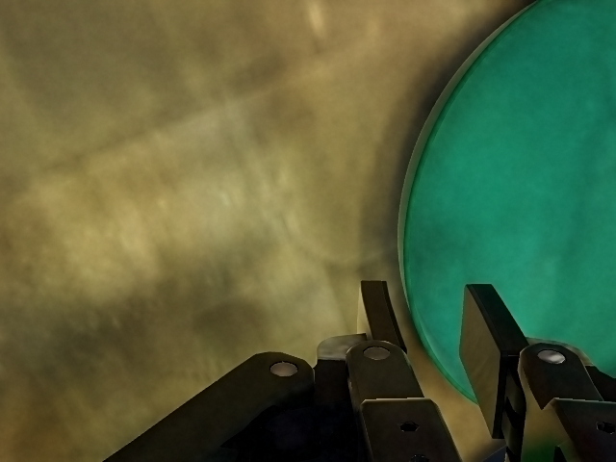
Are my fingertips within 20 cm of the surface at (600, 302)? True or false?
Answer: True
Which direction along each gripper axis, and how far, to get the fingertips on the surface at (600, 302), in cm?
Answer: Right 9.7 cm, then down 4.5 cm, then forward 11.2 cm
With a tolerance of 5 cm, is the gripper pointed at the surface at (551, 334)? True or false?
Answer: False
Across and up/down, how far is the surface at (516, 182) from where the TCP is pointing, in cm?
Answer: Right 5.0 cm, then up 1.3 cm
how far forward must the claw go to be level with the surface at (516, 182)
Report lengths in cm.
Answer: Roughly 9.5 cm
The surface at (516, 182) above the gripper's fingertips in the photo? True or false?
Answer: True
